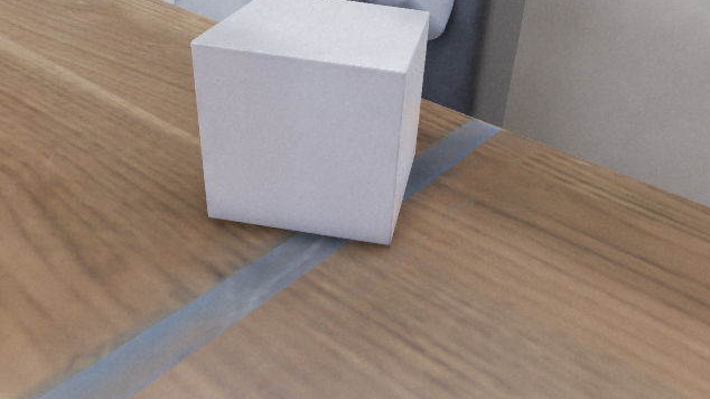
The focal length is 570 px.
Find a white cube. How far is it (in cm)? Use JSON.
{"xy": [349, 133], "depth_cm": 17.7}
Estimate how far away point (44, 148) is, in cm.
22.8
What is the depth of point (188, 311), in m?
0.16
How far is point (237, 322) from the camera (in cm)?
16.2
